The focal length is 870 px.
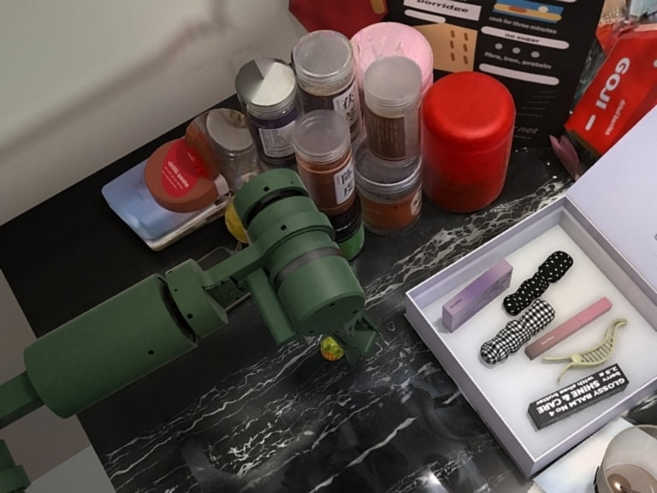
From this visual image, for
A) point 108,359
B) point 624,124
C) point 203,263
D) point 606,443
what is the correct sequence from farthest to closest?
point 203,263 > point 624,124 > point 606,443 > point 108,359

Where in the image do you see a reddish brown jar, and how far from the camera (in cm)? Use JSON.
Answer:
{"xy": [328, 134], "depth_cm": 89.9}

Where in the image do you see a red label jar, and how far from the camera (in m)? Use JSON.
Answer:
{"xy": [182, 186], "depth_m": 1.044}

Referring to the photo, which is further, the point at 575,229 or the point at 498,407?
the point at 575,229

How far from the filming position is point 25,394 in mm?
625

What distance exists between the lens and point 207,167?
1016 mm

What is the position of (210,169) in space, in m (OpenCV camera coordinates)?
(-0.138, -0.089, 1.020)

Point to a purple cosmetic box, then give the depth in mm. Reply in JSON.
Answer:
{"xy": [452, 314], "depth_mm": 948}

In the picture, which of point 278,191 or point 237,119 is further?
point 237,119

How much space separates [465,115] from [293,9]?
302 mm

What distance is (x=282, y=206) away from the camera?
63.0cm

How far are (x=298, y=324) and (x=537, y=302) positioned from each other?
448mm

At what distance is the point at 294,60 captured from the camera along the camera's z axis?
34.92 inches

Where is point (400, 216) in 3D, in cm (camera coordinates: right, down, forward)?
(8.5, -3.6, 102.7)

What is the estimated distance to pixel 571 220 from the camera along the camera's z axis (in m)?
1.010

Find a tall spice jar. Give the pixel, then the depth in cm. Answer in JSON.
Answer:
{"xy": [396, 97], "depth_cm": 87.2}

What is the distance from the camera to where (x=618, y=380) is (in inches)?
36.29

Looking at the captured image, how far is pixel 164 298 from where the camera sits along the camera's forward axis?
25.14 inches

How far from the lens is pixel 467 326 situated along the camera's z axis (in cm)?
99.3

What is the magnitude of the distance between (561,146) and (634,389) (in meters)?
0.304

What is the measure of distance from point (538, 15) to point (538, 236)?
0.850 feet

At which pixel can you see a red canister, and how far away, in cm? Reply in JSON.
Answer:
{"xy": [446, 185], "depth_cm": 102.4}
